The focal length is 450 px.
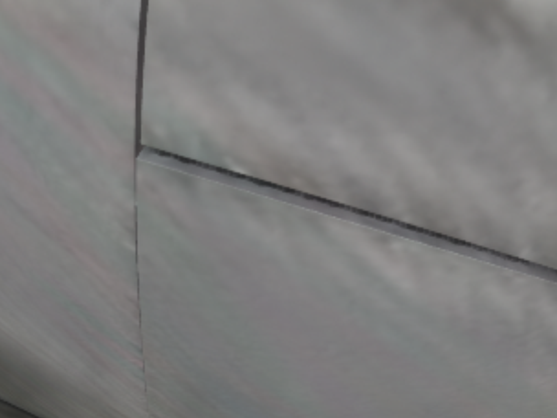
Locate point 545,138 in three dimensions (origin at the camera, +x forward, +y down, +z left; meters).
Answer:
(0.141, -0.025, -0.095)

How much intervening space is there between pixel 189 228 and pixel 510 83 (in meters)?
0.14

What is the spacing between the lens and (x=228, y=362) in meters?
0.29

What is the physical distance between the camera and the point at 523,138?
0.14 metres

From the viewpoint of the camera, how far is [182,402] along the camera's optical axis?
14.48 inches

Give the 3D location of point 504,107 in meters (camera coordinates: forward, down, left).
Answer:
(0.137, -0.034, -0.076)

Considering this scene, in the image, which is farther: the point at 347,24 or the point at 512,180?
the point at 512,180

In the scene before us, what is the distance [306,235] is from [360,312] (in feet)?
0.20

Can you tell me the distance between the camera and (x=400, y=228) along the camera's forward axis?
0.18 metres

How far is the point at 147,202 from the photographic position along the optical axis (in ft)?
0.64

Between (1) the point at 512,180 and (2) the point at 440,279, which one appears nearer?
(1) the point at 512,180

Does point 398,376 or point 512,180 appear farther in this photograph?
point 398,376

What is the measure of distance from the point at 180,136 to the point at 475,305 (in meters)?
0.16

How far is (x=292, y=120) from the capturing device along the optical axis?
0.16 m

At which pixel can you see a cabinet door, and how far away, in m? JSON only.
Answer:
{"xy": [279, 356], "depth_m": 0.270}

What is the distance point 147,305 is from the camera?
10.16 inches

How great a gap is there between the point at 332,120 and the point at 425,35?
44 mm

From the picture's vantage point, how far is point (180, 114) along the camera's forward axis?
0.17 metres
